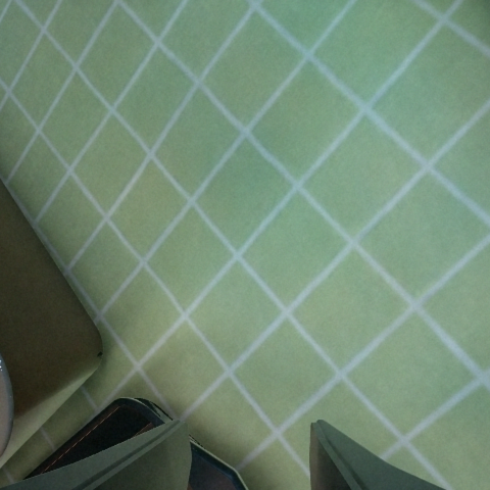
What left/right and up/down correction puts the surface at [247, 5] dead ahead of the jaws?
1.0 cm to the left, 5.9 cm up
how should u move the fingers to reach the surface at [216, 466] (side, height, depth)
2.3 cm to the left, 12.4 cm down, 8.1 cm forward
How far to go forward till I'm level with the surface at [17, 133]?
roughly 25.4 cm
The surface at [247, 5] is how far from the camera?
roughly 25.2 cm
Gripper needs to go left or right to reach the surface at [17, 133]?
left
